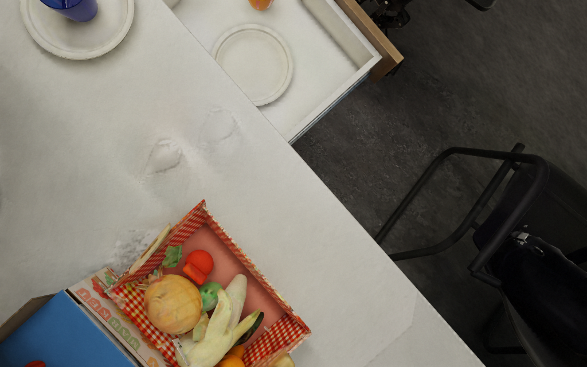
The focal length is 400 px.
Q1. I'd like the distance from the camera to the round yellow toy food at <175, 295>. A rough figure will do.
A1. Around 0.58 meters.

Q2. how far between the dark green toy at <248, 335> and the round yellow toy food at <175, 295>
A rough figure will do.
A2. Around 0.14 meters.

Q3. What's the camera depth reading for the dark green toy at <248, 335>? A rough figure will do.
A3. Around 0.63 meters.

